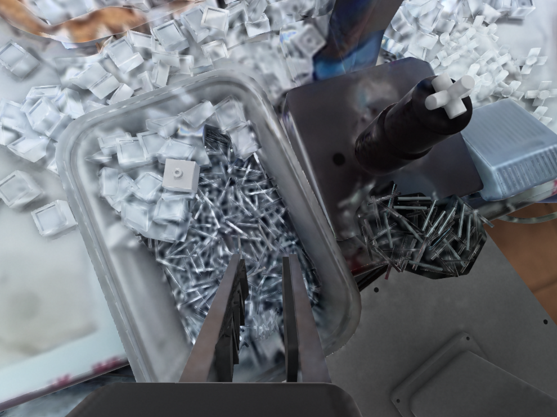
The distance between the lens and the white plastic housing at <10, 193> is 162mm.
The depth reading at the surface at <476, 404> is 337mm.
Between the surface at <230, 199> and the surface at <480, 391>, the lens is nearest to the surface at <230, 199>.
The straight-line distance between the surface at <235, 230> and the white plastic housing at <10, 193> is 167mm.
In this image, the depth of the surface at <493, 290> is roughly 450mm.
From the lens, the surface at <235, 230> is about 172mm away.
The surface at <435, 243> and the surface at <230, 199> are 140mm apart.
